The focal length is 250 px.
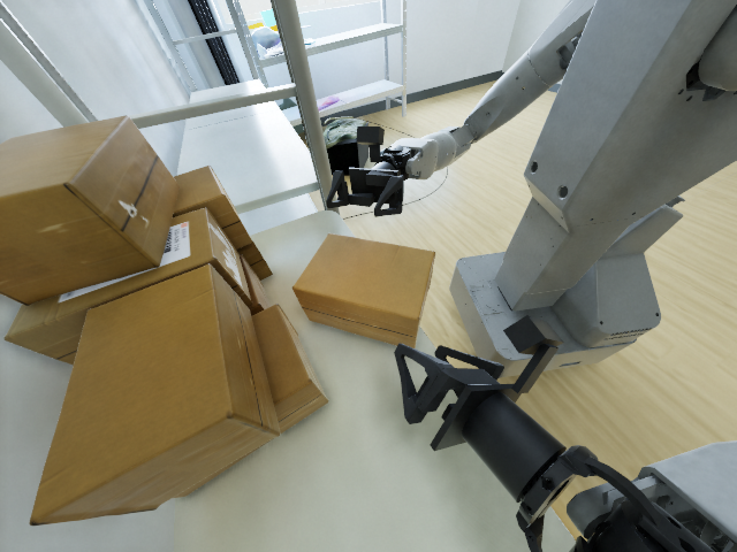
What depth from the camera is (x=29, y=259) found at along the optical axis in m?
0.228

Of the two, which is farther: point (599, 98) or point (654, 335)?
point (654, 335)

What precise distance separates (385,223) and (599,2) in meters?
1.370

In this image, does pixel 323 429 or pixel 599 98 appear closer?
pixel 323 429

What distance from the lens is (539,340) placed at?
0.194 meters

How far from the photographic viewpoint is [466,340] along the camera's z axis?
1.156m

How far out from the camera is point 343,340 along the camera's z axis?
1.362 feet

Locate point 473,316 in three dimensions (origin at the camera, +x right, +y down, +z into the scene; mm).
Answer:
(438, 170, 1018)

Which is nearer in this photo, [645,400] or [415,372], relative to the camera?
[415,372]

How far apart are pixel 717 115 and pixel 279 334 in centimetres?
82.0

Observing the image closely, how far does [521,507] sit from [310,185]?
67.5cm

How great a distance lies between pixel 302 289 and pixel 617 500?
0.360m

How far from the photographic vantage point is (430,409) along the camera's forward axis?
22.5cm

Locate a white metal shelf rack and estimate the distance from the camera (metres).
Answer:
(237,148), 0.833 metres

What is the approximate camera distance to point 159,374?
0.193 meters

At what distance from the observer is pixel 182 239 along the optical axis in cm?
30.6

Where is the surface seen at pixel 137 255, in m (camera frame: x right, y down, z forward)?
(-0.245, -0.021, 0.260)

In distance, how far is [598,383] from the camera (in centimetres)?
99.7

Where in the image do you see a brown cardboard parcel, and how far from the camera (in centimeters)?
(113, 193), 24.3 centimeters
